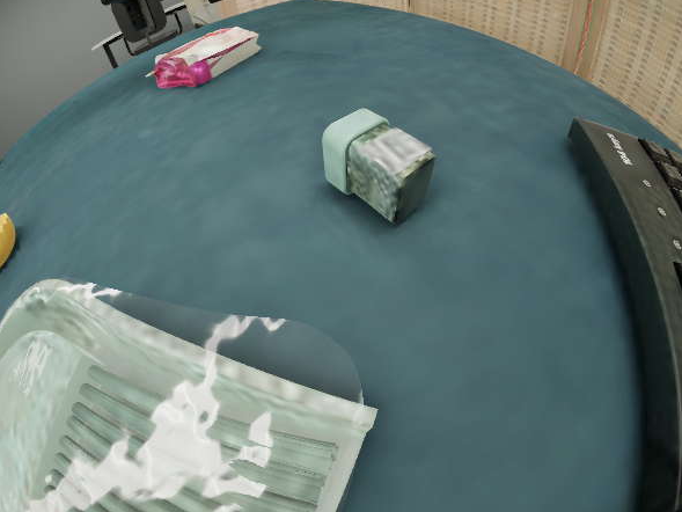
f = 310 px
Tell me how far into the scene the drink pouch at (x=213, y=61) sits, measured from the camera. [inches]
About 8.4 in
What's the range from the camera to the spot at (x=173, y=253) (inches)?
About 4.3 in
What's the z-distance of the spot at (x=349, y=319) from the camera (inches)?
About 3.4 in
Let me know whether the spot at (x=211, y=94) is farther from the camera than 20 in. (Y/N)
N
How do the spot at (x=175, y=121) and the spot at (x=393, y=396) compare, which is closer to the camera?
The spot at (x=393, y=396)
